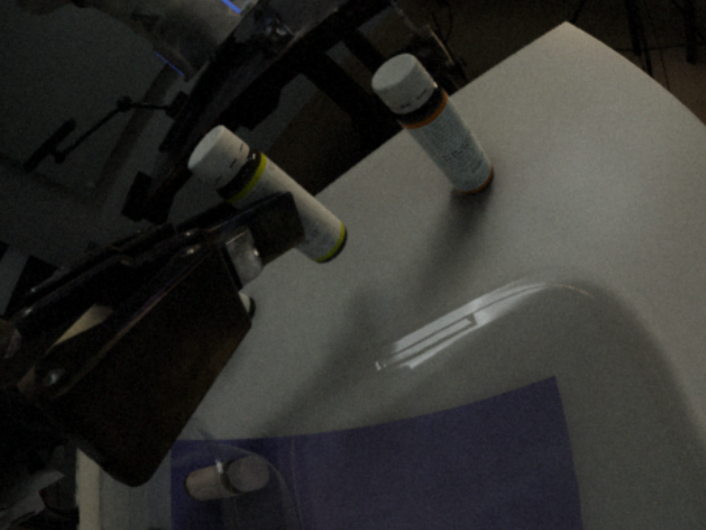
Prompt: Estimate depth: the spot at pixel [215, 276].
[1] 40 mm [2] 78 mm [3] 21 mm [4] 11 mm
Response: 2

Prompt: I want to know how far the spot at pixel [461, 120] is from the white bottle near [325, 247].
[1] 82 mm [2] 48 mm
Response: 1

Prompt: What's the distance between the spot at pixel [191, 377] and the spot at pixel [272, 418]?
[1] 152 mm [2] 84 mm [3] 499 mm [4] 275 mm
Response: 1

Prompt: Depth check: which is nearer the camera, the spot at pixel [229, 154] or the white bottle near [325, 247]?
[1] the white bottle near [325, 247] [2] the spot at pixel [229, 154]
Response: 2

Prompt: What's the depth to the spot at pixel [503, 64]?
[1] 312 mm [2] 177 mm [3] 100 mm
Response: 2

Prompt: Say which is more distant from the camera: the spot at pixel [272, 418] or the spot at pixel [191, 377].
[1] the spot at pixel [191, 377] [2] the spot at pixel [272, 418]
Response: 2

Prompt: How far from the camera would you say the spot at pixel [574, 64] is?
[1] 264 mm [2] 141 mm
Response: 2

